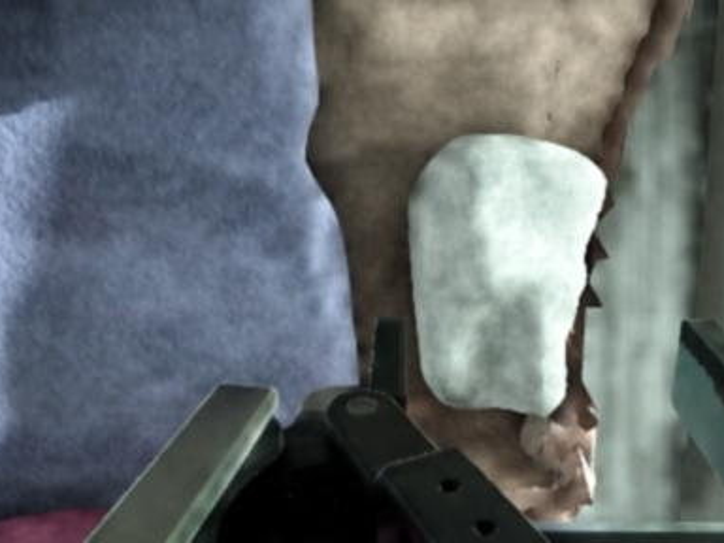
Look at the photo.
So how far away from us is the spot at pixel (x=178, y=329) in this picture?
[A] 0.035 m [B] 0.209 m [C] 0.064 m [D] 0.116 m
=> B
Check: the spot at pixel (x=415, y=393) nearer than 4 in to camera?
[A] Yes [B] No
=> B
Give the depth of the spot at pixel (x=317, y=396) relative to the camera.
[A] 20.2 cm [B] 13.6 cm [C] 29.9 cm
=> B
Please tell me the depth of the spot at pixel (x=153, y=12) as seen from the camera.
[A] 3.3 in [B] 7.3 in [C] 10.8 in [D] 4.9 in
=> B
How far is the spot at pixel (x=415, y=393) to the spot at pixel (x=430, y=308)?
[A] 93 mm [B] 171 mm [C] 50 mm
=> C
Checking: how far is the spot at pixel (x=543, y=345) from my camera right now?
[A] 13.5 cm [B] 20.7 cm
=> B
